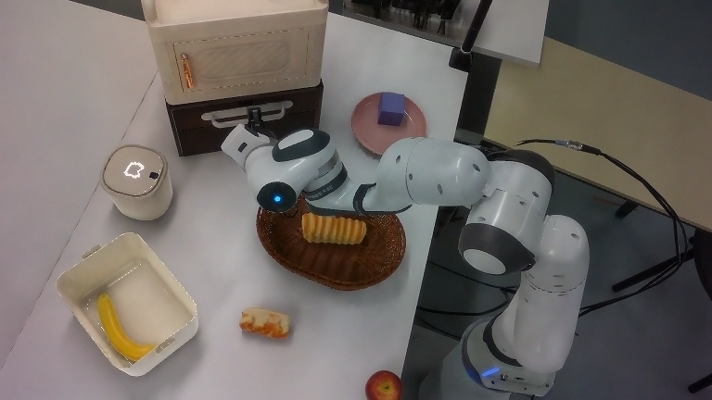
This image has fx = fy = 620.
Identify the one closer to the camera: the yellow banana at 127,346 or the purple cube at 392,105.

the yellow banana

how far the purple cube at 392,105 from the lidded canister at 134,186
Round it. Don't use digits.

sixty-six centimetres

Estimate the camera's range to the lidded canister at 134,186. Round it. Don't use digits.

one hundred thirty-four centimetres

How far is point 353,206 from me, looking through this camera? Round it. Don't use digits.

one hundred seventeen centimetres

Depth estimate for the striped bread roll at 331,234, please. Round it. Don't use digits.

one hundred forty-four centimetres

